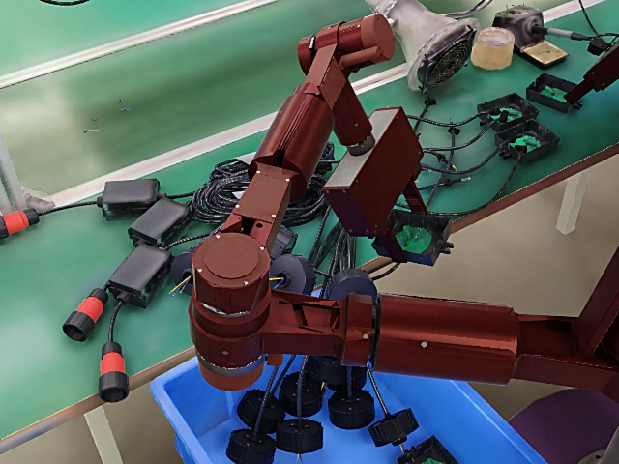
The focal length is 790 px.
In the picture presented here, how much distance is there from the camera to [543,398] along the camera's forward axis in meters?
1.626

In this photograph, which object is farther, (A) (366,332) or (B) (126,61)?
(B) (126,61)

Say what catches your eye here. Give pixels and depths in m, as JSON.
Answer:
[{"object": "black cable assembly", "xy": [152, 267], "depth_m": 1.178}, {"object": "flexible tube", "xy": [424, 42], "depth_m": 1.468}, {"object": "black corded socket", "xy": [343, 412], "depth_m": 1.168}]

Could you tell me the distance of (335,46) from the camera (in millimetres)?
879

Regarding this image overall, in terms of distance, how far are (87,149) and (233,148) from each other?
273 mm

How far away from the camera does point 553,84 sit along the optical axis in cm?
156.6

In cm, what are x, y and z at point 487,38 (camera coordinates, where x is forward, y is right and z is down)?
(165.6, 37.5, -40.7)

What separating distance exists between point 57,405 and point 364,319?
54.9 cm

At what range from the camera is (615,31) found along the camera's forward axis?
1.730 metres

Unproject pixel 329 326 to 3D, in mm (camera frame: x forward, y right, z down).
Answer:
(709, 18, 85)

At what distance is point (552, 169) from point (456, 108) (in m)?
0.240

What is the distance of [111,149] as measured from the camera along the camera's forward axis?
1.467 metres

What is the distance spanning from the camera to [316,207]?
51.05 inches

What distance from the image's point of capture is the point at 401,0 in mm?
1528

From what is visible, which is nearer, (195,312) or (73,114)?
(195,312)

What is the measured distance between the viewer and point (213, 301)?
655mm

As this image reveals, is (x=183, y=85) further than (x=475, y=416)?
Yes

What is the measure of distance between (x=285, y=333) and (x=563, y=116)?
39.45 inches
